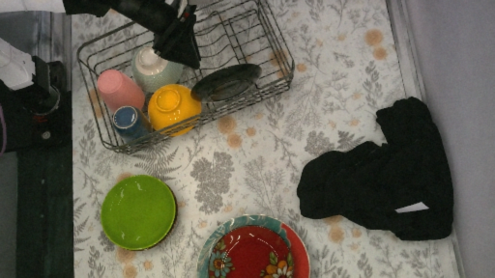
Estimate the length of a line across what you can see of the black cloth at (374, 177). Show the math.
Actual size ~ 29.0 cm
Edges: (296, 193), (448, 163)
Apparent size = sqrt((448 - 296)**2 + (193 - 163)**2) = 155 px
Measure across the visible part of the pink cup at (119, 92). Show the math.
Actual size ~ 7.1 cm
Edges: (107, 105), (132, 80)
Apparent size = sqrt((132 - 107)**2 + (105 - 80)**2) = 35 px
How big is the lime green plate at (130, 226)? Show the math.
Actual size ~ 15.3 cm
Edges: (110, 240), (166, 184)
Apparent size = sqrt((166 - 110)**2 + (240 - 184)**2) = 79 px
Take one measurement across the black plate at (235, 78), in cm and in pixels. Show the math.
Actual size ~ 14.9 cm
Edges: (191, 97), (261, 69)
Apparent size = sqrt((261 - 191)**2 + (97 - 69)**2) = 75 px
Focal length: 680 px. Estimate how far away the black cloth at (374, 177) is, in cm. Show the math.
Distance = focal length * actual size / apparent size = 680 * 29.0 / 155 = 127.2 cm
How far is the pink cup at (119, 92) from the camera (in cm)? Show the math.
Distance = focal length * actual size / apparent size = 680 * 7.1 / 35 = 137.9 cm
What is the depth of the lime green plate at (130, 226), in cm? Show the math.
Distance = focal length * actual size / apparent size = 680 * 15.3 / 79 = 131.7 cm
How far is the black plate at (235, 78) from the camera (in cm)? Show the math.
Distance = focal length * actual size / apparent size = 680 * 14.9 / 75 = 135.1 cm
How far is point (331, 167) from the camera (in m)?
1.33
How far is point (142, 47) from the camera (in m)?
1.43
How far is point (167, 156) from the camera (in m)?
1.41
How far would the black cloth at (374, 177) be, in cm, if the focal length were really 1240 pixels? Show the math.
Distance = focal length * actual size / apparent size = 1240 * 29.0 / 155 = 232.0 cm
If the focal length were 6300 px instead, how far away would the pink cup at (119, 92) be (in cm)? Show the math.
Distance = focal length * actual size / apparent size = 6300 * 7.1 / 35 = 1278.0 cm
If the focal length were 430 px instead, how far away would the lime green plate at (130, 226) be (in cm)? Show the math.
Distance = focal length * actual size / apparent size = 430 * 15.3 / 79 = 83.3 cm
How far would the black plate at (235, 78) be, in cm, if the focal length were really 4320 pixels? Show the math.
Distance = focal length * actual size / apparent size = 4320 * 14.9 / 75 = 858.2 cm
